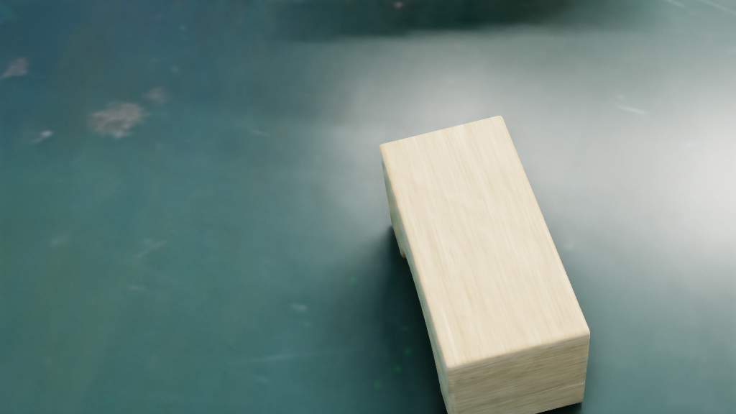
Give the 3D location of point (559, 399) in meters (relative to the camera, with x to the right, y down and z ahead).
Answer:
(0.040, 0.040, 0.218)

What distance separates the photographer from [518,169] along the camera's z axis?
0.224 metres

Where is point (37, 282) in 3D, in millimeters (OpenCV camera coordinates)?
(-81, 19, 258)

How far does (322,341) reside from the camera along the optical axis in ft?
0.782

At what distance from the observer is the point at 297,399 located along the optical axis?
0.230 meters

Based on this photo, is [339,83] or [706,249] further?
[339,83]

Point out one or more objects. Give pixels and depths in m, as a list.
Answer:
- natural wood arch block (481,202): 0.220 m

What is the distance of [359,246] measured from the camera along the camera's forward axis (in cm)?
25.3

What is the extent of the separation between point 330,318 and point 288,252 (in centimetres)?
2.2

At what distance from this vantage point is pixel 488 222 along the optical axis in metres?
0.216

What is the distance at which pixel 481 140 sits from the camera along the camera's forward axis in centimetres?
23.0

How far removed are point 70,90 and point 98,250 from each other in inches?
2.31

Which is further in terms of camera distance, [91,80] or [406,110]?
[91,80]

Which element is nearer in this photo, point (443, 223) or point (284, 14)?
point (443, 223)

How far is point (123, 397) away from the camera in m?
0.235

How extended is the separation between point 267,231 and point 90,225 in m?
0.046

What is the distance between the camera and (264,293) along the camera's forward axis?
248 mm

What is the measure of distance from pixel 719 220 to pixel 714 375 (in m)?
0.041
